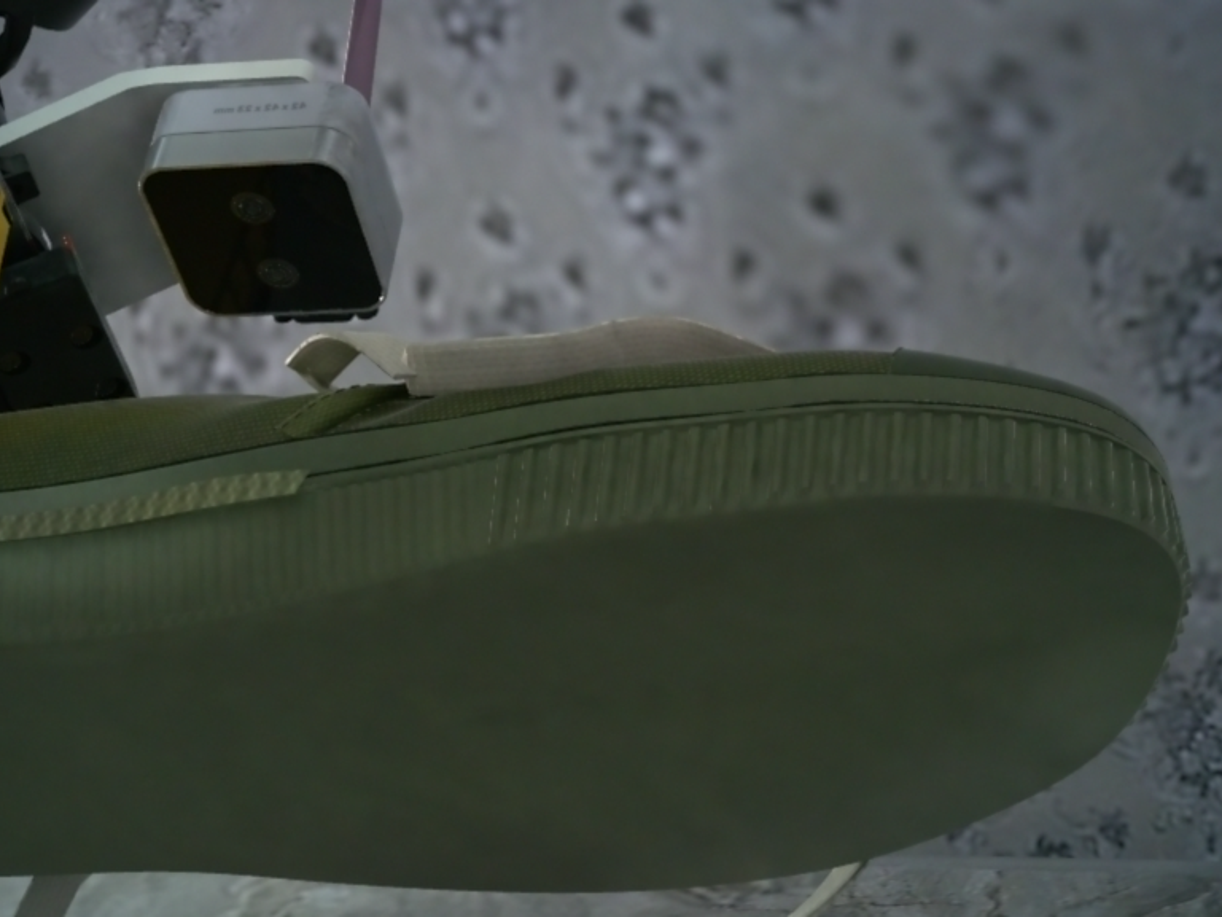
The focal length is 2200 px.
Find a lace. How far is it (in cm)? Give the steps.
Position in the image: (307, 360)
Endpoints: (288, 367), (766, 345)
Span in the image = √((766 − 288)² + (367 − 345)²) = 479 px
True span ≈ 8.1 cm
Depth = focal length × true span ÷ span in the image = 2200 × 8.1 ÷ 479 = 37.2 cm
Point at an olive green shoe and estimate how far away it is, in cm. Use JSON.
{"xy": [778, 599], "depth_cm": 33.1}
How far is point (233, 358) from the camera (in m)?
0.803
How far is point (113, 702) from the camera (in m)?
0.353
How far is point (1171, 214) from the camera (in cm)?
69.0
